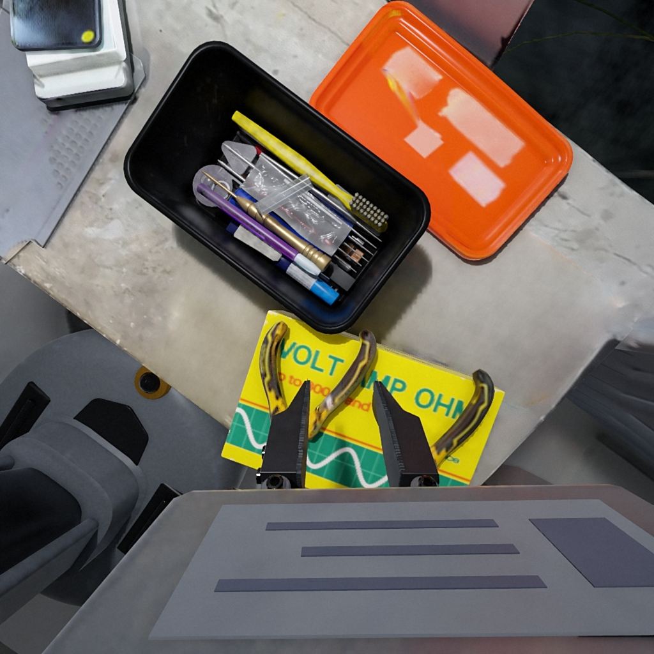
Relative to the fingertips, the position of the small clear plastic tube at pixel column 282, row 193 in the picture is higher.
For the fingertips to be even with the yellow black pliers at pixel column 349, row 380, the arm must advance 4.4 cm.
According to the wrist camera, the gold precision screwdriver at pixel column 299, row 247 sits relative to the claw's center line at 4.5 cm up.
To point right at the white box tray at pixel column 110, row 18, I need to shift 18.0 cm to the left and 20.6 cm up.
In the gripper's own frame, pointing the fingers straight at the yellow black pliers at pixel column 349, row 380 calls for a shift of 0.8 cm to the right and 3.1 cm down.
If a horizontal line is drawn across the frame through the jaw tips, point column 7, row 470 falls below it.
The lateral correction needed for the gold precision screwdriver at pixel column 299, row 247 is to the left.
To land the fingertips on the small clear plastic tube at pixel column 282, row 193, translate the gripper 3.9 cm to the left, 8.4 cm up and 10.9 cm forward.
